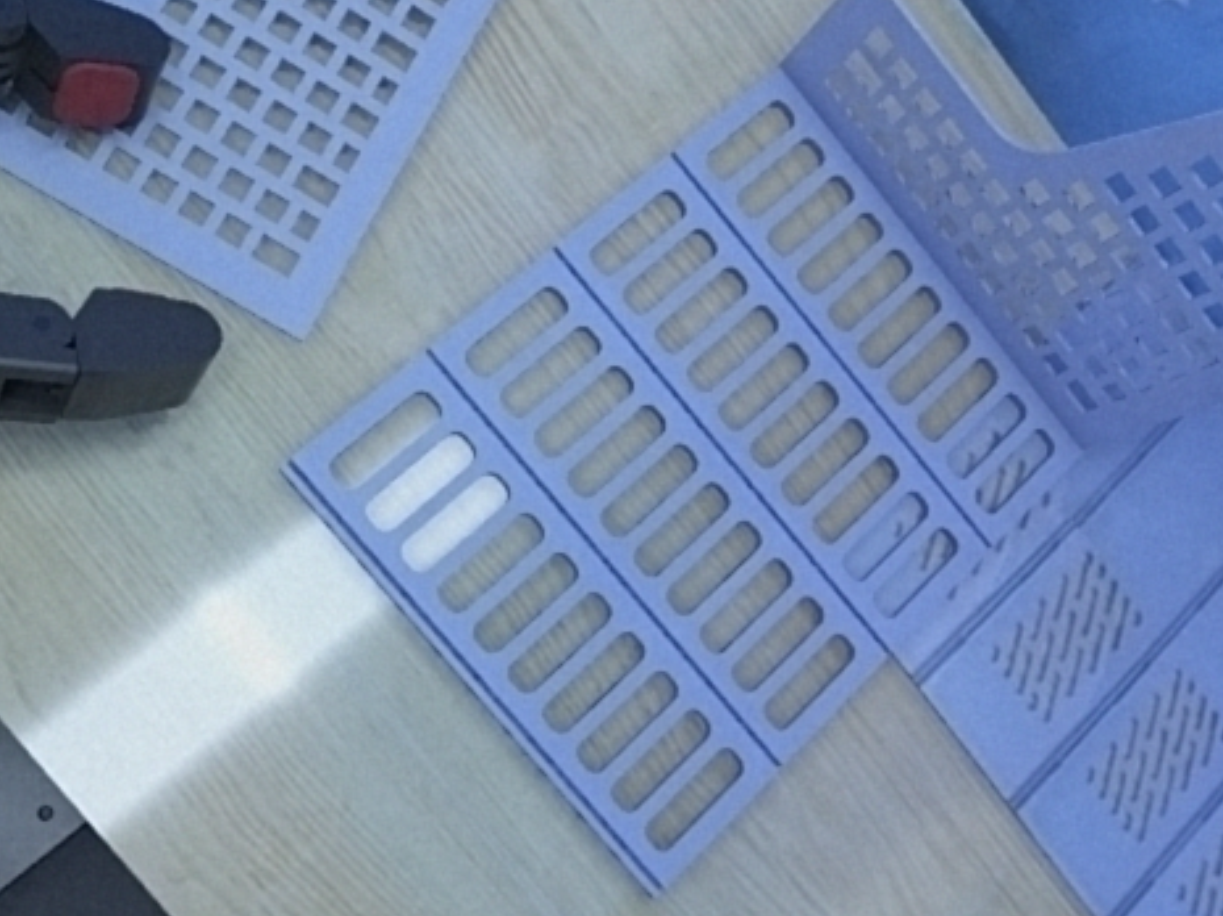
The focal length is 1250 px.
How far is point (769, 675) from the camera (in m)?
0.584
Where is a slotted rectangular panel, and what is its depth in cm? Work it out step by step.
Position in the image: (661, 390)
Endpoints: (528, 268), (876, 668)
Span in pixels = √((876 - 528)² + (668 - 268)²) = 530 px
Real span ≈ 25.1 cm
Depth = focal length × real span / span in pixels = 1250 × 25.1 / 530 = 59.2 cm
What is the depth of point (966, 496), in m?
0.623
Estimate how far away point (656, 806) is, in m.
0.560
